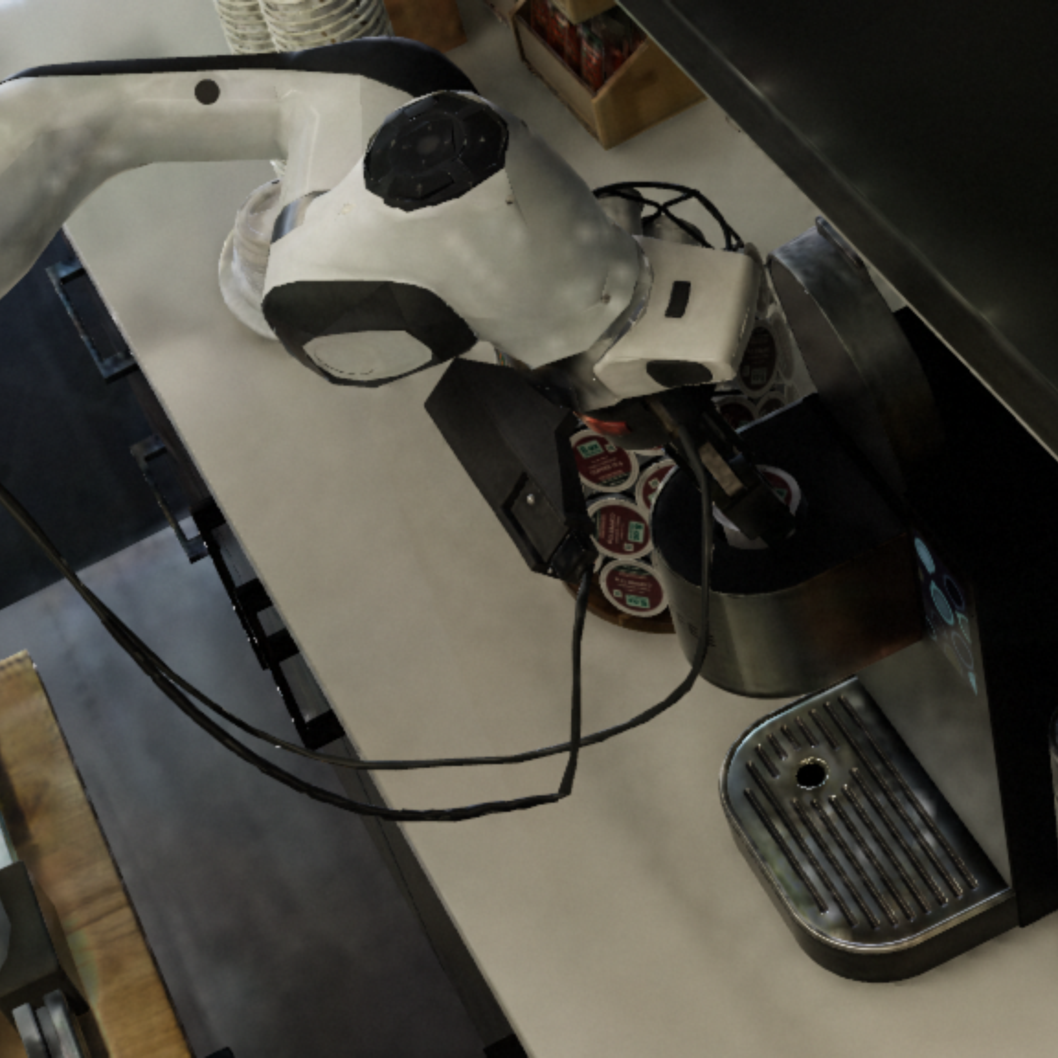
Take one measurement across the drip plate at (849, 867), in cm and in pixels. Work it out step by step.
Real span ≈ 12.3 cm
Opposite edges: (773, 888), (929, 775)
Span in pixels = √((929 − 773)² + (888 − 775)²) = 193 px
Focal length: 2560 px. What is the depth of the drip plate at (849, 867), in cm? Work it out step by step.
Distance from the camera = focal length × real span ÷ span in pixels = 2560 × 12.3 ÷ 193 = 163.2 cm
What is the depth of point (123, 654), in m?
3.105
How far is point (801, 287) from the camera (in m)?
1.336
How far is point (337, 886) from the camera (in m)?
2.793
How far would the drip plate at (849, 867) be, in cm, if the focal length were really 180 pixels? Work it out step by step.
Distance from the camera = focal length × real span ÷ span in pixels = 180 × 12.3 ÷ 193 = 11.5 cm
